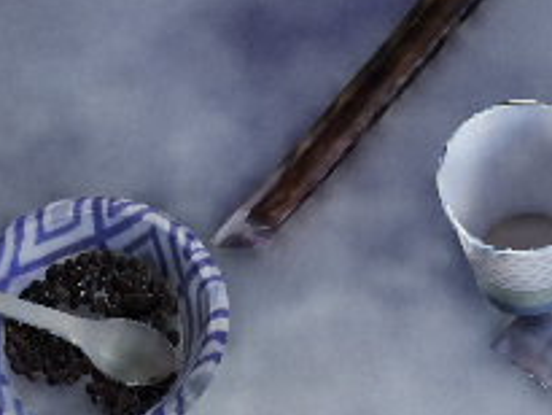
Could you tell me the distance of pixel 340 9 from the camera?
1.899 meters

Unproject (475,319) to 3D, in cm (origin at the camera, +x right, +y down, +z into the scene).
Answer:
(10.8, 6.0, 180.8)

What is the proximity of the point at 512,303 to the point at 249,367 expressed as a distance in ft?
0.485

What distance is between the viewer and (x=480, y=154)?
1760 mm

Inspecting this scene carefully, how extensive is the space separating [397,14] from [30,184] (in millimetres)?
227

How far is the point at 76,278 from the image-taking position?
6.013ft

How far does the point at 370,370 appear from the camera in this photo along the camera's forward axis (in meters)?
1.802

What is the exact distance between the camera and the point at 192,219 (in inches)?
72.92

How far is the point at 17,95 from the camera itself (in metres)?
1.897

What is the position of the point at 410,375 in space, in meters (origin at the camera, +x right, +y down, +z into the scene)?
(0.072, 0.090, 1.798)

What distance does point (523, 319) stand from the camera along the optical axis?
1.800 metres

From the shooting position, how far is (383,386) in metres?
1.797
